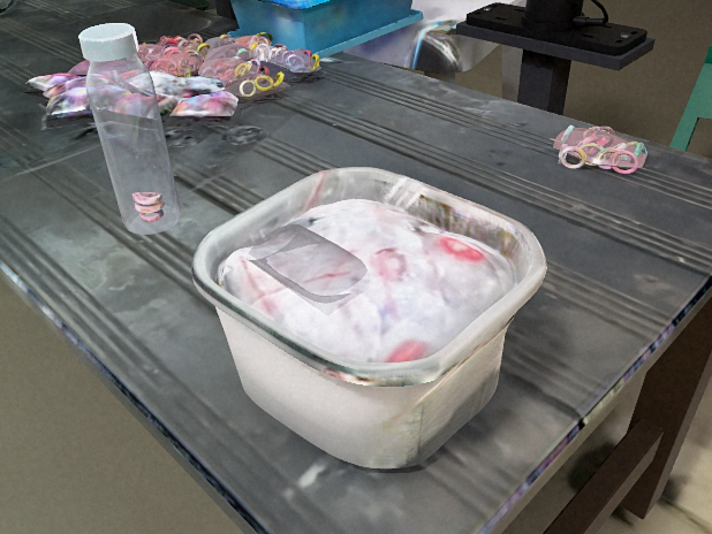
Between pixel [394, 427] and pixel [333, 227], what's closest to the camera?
Pixel [394, 427]

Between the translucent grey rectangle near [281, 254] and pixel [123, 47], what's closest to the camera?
The translucent grey rectangle near [281, 254]

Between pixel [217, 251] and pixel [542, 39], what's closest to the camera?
Pixel [217, 251]

